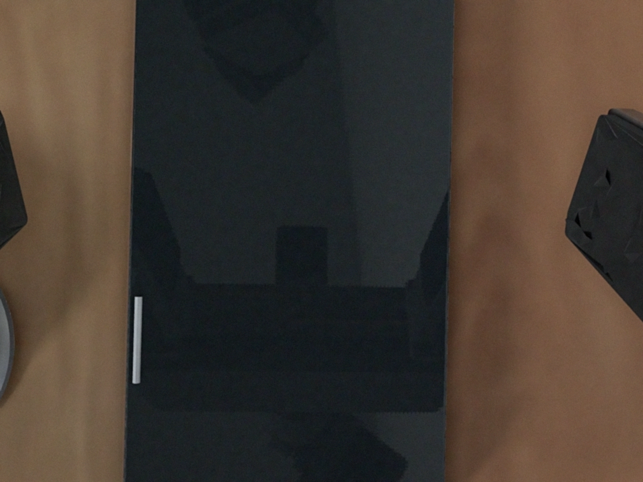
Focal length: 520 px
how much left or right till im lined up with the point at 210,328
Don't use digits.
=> Left by twenty-three millimetres
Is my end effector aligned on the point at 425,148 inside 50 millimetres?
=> Yep
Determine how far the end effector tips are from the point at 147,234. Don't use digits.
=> Fifty-two millimetres
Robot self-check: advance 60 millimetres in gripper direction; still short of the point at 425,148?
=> Nope
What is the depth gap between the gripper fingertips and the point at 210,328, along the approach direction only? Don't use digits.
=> Fifteen millimetres
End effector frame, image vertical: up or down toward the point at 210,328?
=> Down
